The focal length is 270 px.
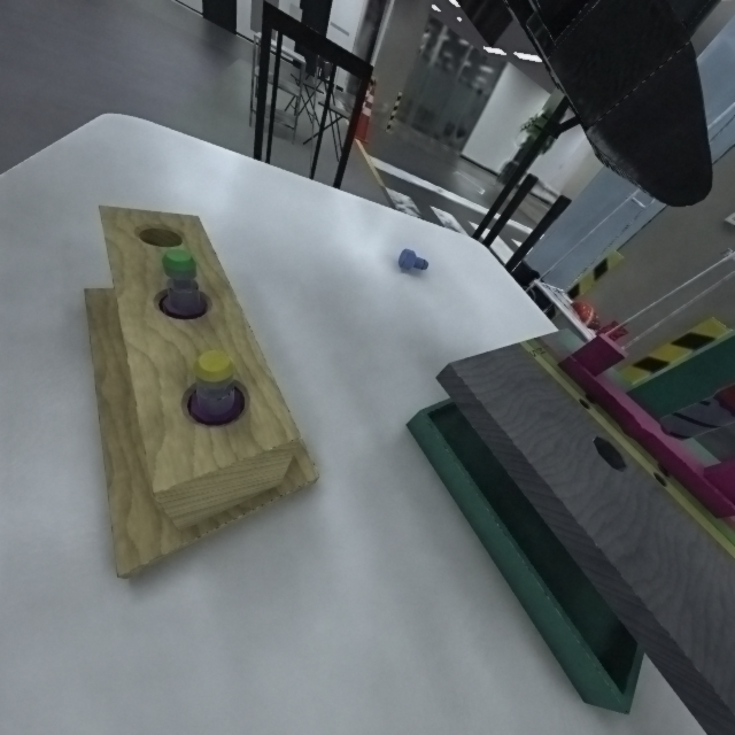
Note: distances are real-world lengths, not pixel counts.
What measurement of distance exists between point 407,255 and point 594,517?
295 millimetres

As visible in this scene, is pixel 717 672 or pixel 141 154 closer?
pixel 717 672

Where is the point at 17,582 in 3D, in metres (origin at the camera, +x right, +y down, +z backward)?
(-0.114, 0.070, -0.088)

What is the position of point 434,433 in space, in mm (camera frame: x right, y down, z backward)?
(41, 41, -166)

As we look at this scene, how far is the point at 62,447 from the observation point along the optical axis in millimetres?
113

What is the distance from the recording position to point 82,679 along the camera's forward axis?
0.081 metres

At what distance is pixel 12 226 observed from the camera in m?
0.170

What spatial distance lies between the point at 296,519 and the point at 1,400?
13.7 cm

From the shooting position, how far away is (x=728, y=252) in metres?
1.070

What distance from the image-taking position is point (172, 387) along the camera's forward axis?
0.085m

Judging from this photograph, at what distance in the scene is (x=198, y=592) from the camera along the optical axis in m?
0.101

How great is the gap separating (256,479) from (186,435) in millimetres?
34

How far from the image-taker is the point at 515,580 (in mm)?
140

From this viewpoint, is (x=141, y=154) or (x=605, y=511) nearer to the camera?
(x=605, y=511)

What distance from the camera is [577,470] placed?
0.131m

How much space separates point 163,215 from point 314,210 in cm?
25.4

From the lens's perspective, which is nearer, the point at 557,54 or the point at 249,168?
the point at 557,54
